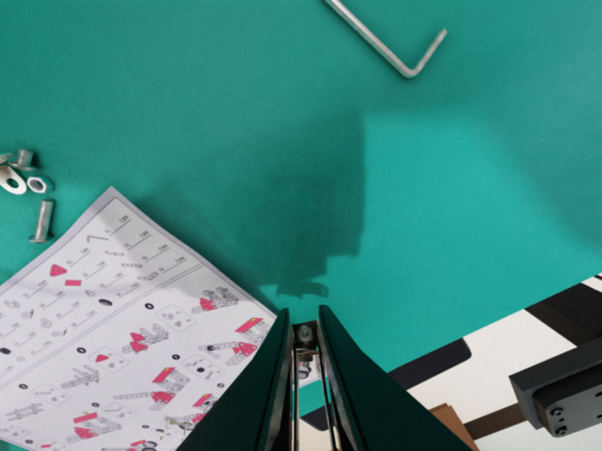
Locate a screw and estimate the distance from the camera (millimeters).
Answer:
[25, 157], 79 millimeters

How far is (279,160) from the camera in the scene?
0.295ft

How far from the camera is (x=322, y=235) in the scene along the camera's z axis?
106 mm

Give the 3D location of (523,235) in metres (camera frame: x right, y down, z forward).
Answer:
(0.126, 0.006, 0.116)

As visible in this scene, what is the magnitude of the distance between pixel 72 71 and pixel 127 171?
0.036 meters

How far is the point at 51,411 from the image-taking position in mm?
139

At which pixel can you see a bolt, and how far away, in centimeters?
(36, 238), 9.0 centimeters

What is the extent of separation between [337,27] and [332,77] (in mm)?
15

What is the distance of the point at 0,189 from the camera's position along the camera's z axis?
0.086 meters

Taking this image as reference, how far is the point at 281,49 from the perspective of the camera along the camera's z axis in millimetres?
75

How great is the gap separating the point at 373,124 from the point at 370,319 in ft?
0.372

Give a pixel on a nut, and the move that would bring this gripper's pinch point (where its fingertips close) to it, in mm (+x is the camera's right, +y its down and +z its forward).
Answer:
[30, 180], offset (-110, -60, -9)

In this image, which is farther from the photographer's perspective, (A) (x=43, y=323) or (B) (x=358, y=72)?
(A) (x=43, y=323)

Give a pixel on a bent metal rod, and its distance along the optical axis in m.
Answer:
(429,51), 0.076 m

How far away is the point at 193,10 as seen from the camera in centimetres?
6.9

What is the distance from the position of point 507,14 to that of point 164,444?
33.0 cm

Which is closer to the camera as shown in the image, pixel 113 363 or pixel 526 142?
pixel 526 142

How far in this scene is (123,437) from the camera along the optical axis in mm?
158

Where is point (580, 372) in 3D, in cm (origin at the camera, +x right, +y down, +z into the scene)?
(22.2, 11.7, 16.2)

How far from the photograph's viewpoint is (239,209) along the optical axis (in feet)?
0.319
